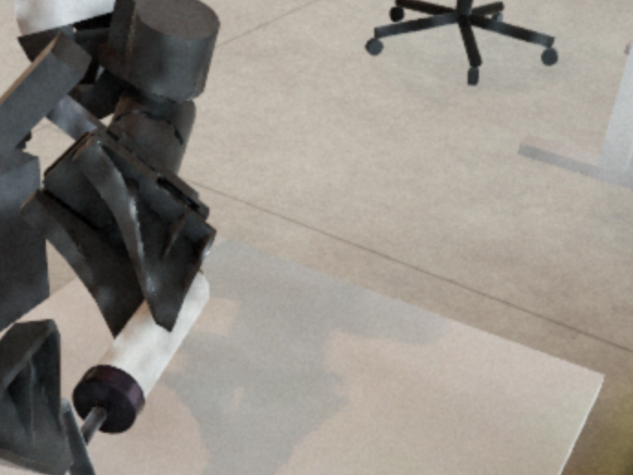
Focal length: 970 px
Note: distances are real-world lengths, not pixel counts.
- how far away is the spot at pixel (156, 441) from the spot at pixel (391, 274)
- roughly 157.5 cm
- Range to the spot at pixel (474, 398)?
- roughly 70.0 cm
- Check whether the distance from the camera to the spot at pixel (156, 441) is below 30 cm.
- no
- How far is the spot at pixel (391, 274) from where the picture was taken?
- roughly 218.2 cm
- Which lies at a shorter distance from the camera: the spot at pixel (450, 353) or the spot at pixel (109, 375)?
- the spot at pixel (109, 375)
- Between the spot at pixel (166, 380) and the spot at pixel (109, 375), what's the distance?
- roughly 16.0 cm
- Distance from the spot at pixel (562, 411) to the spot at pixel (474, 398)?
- roughly 6.2 cm
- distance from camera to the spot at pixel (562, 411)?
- roughly 69.7 cm
